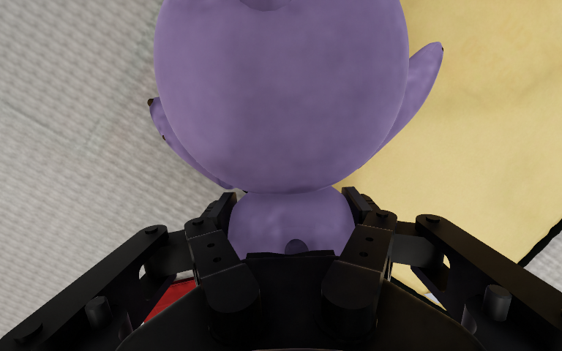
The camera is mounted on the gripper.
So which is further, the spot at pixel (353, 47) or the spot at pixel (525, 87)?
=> The spot at pixel (525, 87) sits farther back.
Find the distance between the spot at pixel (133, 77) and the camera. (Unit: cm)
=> Approximately 18.5 centimeters.
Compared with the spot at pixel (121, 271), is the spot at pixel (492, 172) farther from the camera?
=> yep
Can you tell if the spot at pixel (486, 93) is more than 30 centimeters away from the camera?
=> nope
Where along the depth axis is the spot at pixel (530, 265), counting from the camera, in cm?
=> Depth: 23.1 centimeters.
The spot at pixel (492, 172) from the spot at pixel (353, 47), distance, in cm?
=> I'd say 19.5 centimeters.
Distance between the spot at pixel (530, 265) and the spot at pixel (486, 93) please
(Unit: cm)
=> approx 17.6 centimeters
